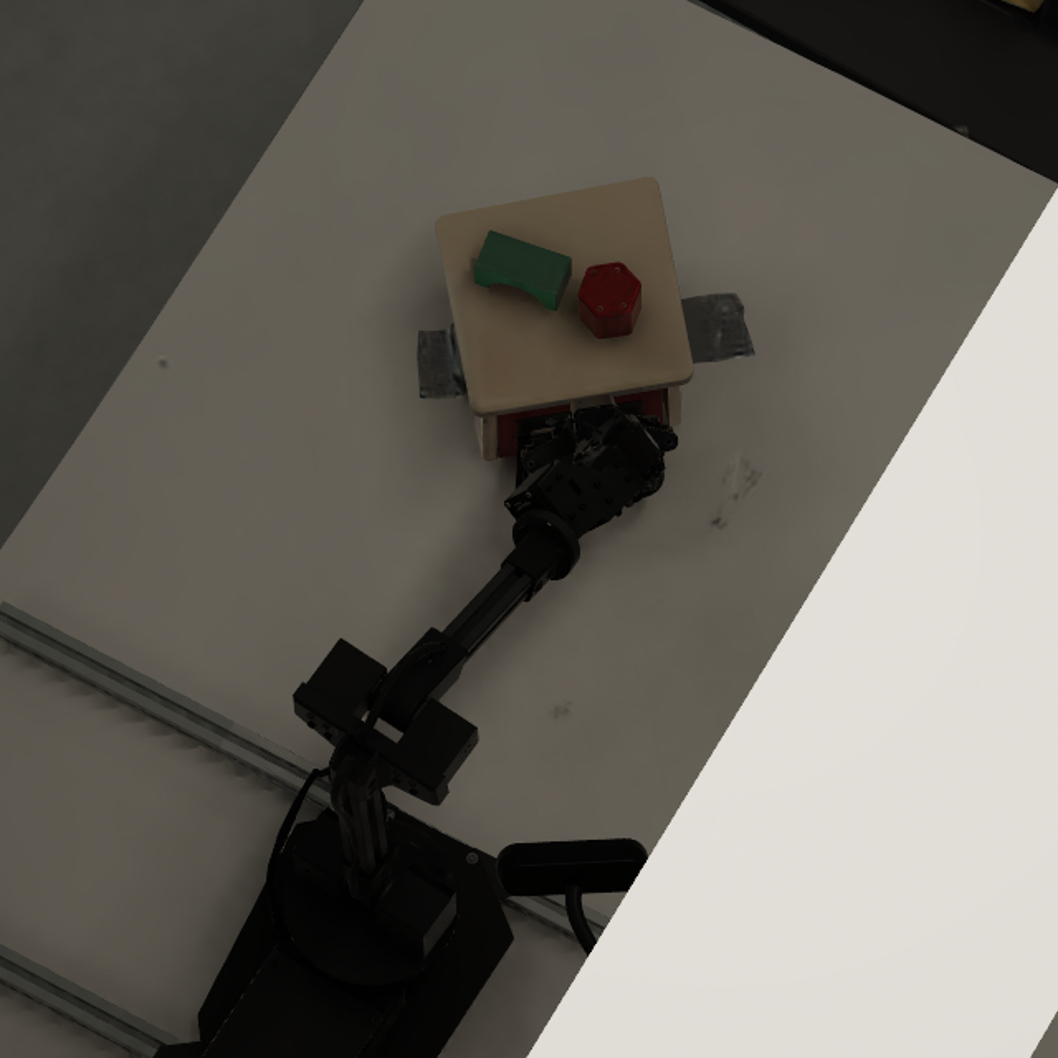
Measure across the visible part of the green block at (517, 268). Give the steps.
Physical size ≈ 6.2 cm
Endpoints: (479, 255), (566, 285)
Size in pixels = √((566 - 479)² + (285 - 255)²) = 92 px
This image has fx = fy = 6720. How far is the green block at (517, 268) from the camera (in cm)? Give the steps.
Depth = focal length · physical size / size in pixels = 6720 · 6.2 / 92 = 452.9 cm
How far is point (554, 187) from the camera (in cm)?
465.9
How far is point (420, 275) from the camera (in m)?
4.636
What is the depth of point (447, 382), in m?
4.609
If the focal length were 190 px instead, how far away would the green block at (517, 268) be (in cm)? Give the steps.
Depth = focal length · physical size / size in pixels = 190 · 6.2 / 92 = 12.8 cm
